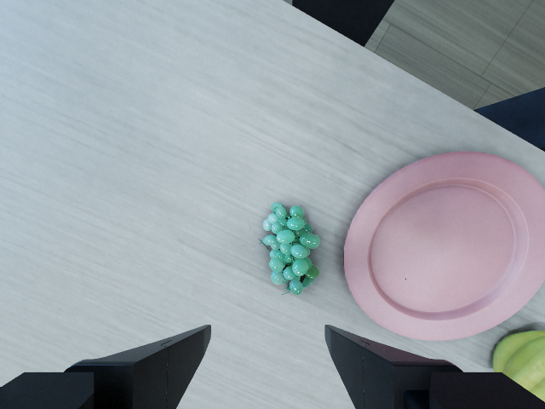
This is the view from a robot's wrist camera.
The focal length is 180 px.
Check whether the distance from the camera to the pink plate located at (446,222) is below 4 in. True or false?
false
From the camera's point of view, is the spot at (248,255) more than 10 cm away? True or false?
true
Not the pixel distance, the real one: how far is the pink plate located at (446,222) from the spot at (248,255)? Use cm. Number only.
25.5
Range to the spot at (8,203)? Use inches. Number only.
10.3
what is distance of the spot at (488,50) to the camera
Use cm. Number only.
75.7
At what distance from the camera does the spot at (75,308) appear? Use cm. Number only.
28.7
